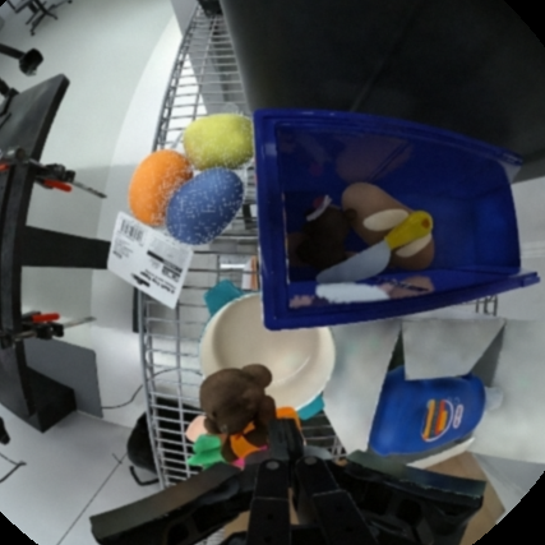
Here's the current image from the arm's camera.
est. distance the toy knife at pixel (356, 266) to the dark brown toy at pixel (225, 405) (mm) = 169
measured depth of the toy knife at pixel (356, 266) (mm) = 224
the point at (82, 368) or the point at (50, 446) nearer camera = point at (50, 446)
